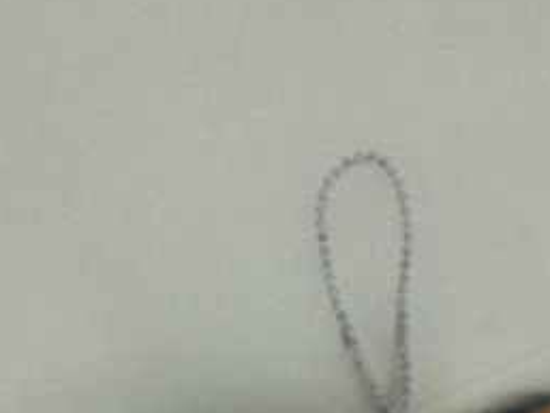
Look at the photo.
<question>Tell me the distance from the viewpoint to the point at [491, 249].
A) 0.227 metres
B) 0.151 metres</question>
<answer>B)</answer>
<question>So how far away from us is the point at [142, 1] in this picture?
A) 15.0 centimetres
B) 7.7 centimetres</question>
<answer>A)</answer>
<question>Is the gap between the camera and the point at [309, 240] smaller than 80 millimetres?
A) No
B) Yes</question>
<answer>A)</answer>
